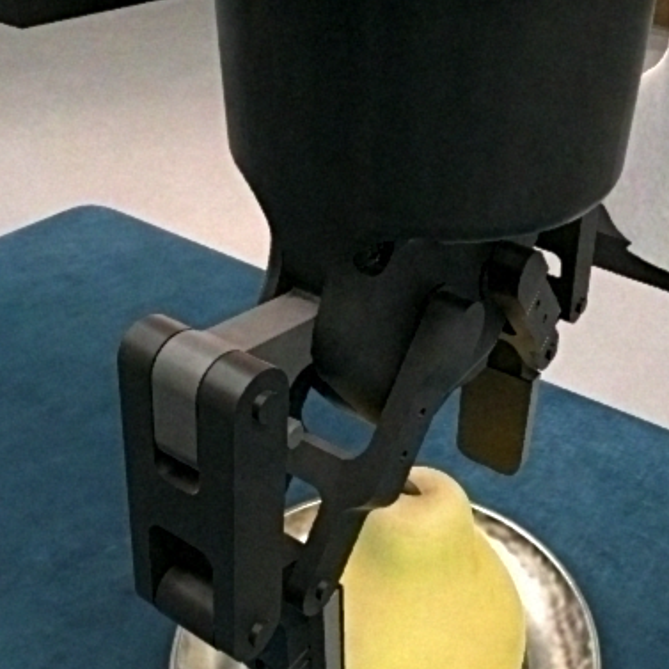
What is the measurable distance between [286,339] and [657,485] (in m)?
0.26

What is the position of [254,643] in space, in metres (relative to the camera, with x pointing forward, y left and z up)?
(0.146, 0.013, -0.054)

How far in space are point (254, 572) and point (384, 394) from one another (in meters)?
0.04

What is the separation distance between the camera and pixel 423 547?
0.697ft

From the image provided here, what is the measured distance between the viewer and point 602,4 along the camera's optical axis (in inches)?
4.59

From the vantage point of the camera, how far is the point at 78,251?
20.46 inches

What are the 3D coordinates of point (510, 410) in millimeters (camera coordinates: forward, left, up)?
(237, -51, -22)

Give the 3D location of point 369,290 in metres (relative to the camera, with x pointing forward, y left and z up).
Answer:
(0.141, -0.006, 0.007)

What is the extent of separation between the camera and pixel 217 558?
0.14 m

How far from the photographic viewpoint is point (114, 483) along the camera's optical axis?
0.35 m

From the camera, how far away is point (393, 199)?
129mm

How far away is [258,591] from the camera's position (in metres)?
0.14

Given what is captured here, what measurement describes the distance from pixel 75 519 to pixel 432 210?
0.26 m

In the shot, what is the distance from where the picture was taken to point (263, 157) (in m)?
0.14

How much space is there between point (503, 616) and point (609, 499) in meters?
0.13

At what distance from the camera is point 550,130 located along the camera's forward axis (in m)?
0.12

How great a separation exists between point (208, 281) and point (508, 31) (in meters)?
0.39

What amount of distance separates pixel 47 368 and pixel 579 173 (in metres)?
0.34
